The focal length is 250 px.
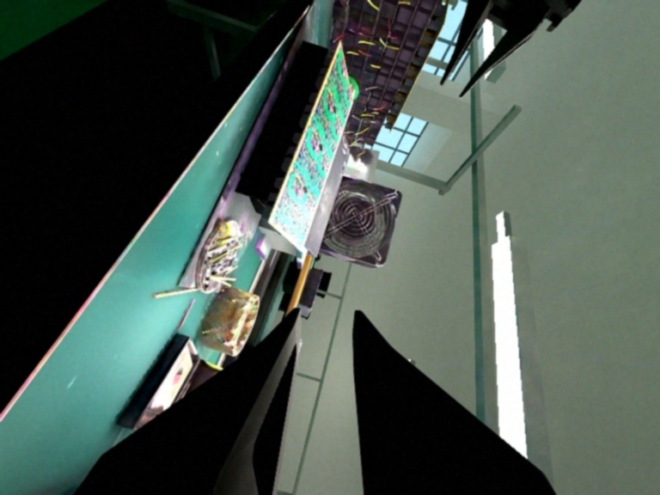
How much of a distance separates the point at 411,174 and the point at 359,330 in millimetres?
1525

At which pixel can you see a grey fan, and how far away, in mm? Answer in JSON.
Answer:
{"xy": [363, 225], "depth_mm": 533}

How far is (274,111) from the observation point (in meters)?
0.326

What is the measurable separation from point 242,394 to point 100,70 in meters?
1.302

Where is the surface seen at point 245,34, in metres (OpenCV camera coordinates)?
(-0.359, -0.901, 1.058)

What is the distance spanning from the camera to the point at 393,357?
69 mm

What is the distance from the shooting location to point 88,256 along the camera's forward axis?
16.2cm

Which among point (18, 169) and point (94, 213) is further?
point (94, 213)

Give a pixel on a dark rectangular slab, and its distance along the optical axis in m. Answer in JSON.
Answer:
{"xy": [297, 88], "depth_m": 0.339}

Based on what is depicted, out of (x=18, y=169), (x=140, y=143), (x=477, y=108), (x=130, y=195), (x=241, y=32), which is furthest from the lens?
(x=477, y=108)

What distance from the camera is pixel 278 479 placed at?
0.259ft

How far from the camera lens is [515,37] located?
0.236 m

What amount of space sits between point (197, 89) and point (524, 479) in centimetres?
179.6

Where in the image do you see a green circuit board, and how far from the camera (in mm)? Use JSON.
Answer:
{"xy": [319, 156], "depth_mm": 362}

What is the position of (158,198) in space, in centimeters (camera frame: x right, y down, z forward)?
(-13.0, -3.7, 18.9)

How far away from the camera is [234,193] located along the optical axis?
11.93 inches

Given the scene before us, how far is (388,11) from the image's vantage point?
47.9cm

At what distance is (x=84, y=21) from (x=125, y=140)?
38.5cm

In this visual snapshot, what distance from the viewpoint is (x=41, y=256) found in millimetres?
874

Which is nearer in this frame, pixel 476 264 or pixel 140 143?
pixel 476 264

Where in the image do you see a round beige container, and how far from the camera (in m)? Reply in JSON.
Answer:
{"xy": [223, 320], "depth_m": 0.349}
